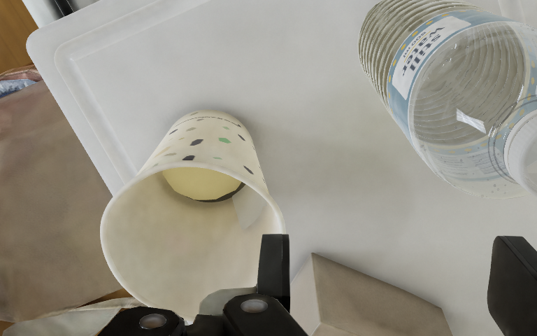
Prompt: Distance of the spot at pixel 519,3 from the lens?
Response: 370mm

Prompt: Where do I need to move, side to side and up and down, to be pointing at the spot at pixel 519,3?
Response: 114mm to the right, 61mm up

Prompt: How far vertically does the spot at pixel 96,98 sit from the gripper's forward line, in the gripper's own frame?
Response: 6mm up

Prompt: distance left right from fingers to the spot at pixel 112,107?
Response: 128mm to the left

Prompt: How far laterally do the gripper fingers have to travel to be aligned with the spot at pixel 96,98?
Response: 136mm to the left

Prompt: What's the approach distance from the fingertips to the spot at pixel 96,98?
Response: 225mm

